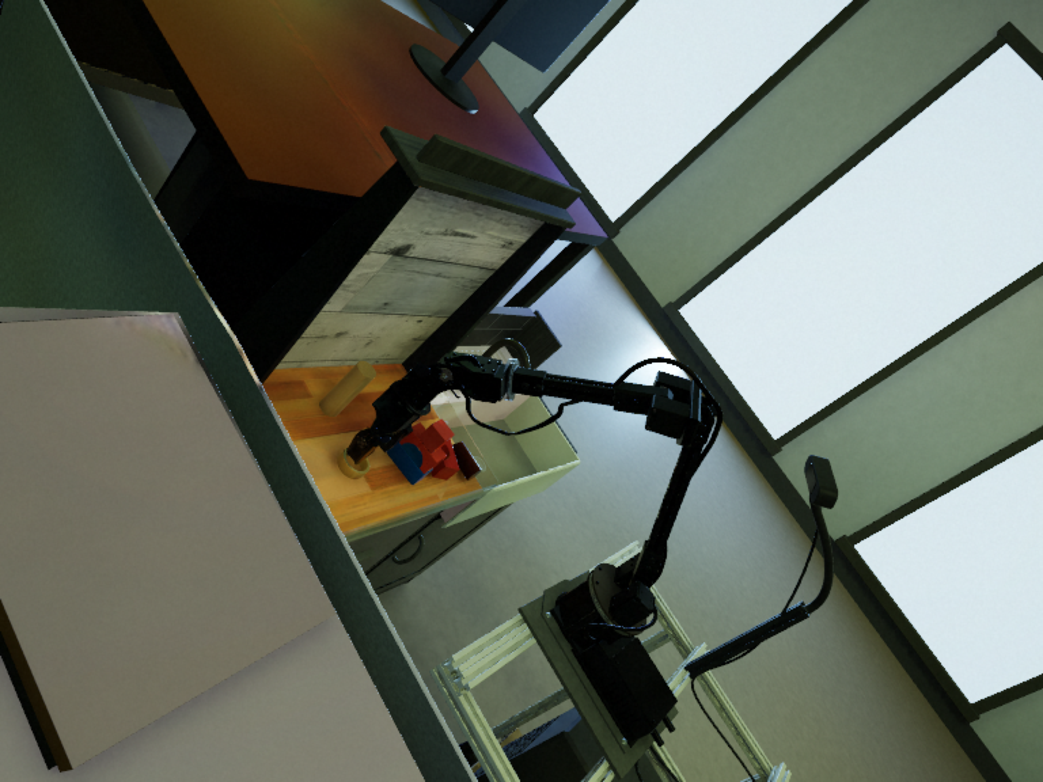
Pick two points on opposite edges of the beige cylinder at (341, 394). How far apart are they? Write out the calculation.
True span ~ 9.3 cm
Edges: (323, 412), (371, 365)
Apparent span = sqrt((371 - 323)**2 + (412 - 365)**2) = 67 px
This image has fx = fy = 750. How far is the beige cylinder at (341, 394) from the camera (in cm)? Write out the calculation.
Depth = focal length * true span / apparent span = 750 * 9.3 / 67 = 104.1 cm
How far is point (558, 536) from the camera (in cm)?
225.9
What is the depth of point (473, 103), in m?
1.74
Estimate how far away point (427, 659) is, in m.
1.60
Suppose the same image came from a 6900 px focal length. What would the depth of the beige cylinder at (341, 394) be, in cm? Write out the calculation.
Depth = focal length * true span / apparent span = 6900 * 9.3 / 67 = 957.8 cm
